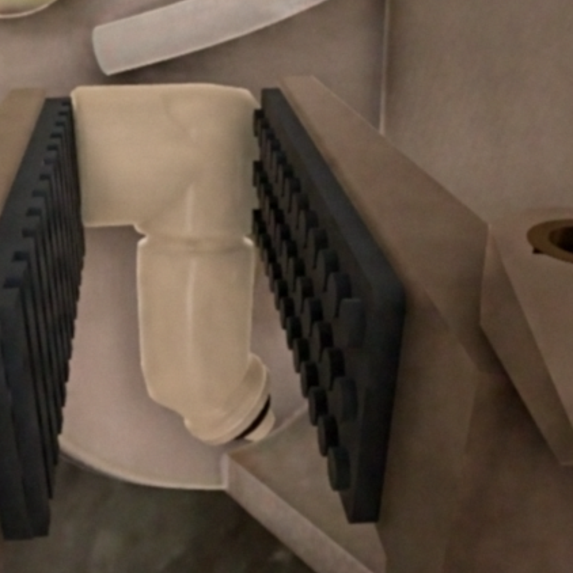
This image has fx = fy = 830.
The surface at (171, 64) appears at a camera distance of 127 millimeters.
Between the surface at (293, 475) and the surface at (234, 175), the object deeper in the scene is the surface at (293, 475).
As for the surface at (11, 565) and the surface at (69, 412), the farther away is the surface at (11, 565).
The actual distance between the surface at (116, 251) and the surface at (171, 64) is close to 29 millimeters.
